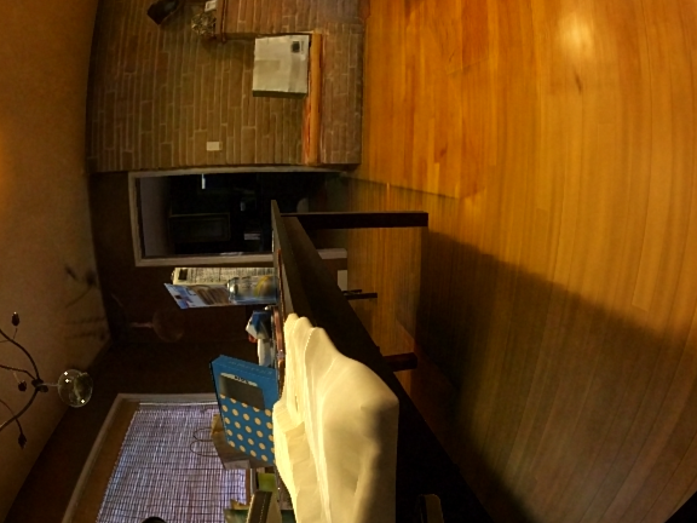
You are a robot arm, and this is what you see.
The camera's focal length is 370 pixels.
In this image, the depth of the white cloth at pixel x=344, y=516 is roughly 7.8 centimeters.
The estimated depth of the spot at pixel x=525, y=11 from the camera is 88.3 centimeters.
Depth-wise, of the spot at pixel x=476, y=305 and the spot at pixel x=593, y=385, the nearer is the spot at pixel x=593, y=385.
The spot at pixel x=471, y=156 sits 134.0 centimeters from the camera.
